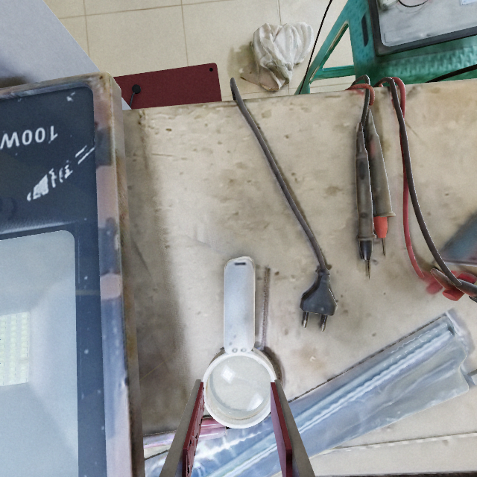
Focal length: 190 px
(1) Compute the distance from the fingertips to the white magnifying glass at pixel (237, 376). Use centimetres. Digits only.
Solution: 5.5
(2) How close are the fingertips to the dark grey power plug at pixel (318, 297), distance-wise, in centimetres? Digits only.
Solution: 10.8
(3) vertical offset, wrist-cam image, gripper line to the point at (182, 223)
Use centimetres.
Solution: 12.5 up
(4) To aim at the dark test probe at pixel (367, 229), where should the TCP go, across and up or down, in centimetres?
Solution: 12.7 to the right, 11.9 up
(5) how much further forward from the gripper tips to the dark test probe at pixel (367, 229)
Use centimetres. Digits only.
Solution: 5.3
